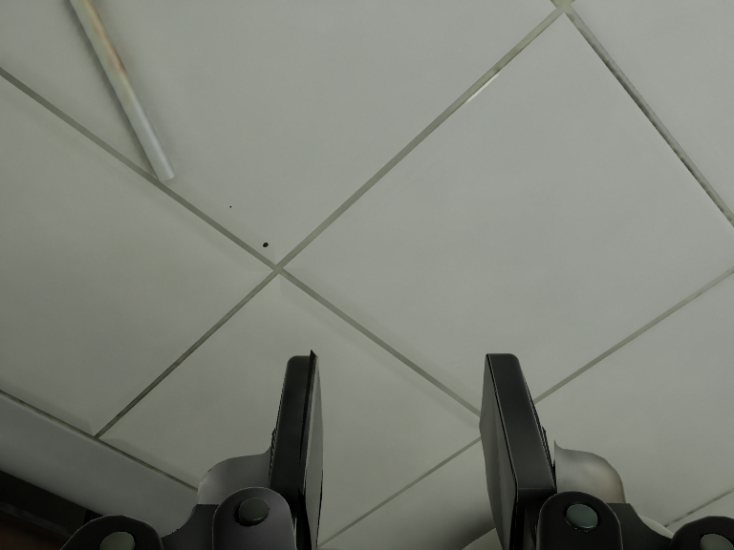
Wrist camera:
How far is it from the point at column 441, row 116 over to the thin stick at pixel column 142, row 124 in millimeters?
80 millimetres.

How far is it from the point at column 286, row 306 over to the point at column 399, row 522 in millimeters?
128 millimetres.

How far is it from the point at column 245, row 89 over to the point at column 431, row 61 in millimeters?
50 millimetres.

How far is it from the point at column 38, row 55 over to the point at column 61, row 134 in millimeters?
21 millimetres.

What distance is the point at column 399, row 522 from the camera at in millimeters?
303 millimetres.

